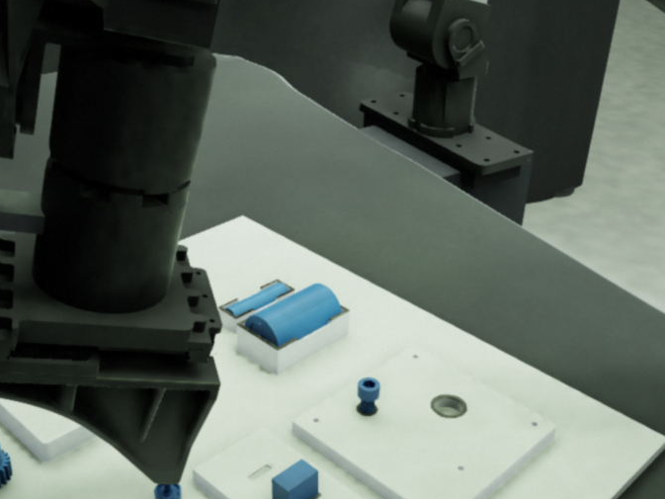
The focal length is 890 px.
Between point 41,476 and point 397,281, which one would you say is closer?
point 41,476

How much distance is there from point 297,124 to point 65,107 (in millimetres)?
636

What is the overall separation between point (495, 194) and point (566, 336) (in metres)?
0.311

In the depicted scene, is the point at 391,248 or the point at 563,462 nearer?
the point at 563,462

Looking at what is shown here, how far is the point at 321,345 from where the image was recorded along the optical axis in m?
0.584

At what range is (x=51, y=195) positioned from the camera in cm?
34.4

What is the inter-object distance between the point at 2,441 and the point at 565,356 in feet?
1.183

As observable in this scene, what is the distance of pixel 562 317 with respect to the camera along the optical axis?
0.644 meters

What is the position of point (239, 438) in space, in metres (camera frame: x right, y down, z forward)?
(-0.053, 0.108, 0.510)

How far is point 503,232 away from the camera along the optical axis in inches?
29.77

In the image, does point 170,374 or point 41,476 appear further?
point 41,476

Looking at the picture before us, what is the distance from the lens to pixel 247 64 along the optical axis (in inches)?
44.42

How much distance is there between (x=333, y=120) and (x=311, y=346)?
1.466ft

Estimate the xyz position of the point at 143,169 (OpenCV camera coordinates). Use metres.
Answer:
(-0.070, -0.030, 0.333)

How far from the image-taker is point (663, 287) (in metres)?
2.134

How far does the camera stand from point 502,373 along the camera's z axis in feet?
1.878

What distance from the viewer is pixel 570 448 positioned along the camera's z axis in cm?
51.2

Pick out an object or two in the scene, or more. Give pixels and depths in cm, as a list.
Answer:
- large blue cylinder (265, 322): 55.7 cm
- small blue fastener (372, 390): 50.8 cm
- thin blue cylinder (256, 300): 61.0 cm
